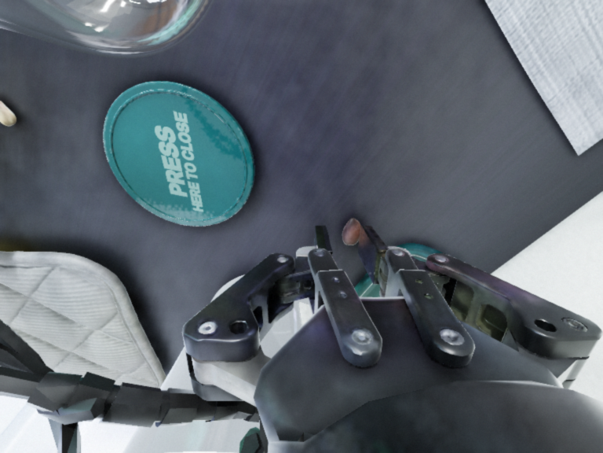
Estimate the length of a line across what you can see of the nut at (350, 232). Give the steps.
Actual span ~ 2.0 cm
Endpoints: (349, 245), (353, 217)
Span in pixels = sqrt((353 - 349)**2 + (245 - 217)**2) = 28 px
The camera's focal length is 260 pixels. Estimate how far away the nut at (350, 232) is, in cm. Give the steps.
Depth = focal length * actual span / span in pixels = 260 * 2.0 / 28 = 18.6 cm
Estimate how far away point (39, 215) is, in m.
0.182
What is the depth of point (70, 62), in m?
0.131
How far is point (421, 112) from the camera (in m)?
0.142
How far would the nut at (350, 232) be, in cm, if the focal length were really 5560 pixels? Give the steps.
Depth = focal length * actual span / span in pixels = 5560 * 2.0 / 28 = 397.1 cm
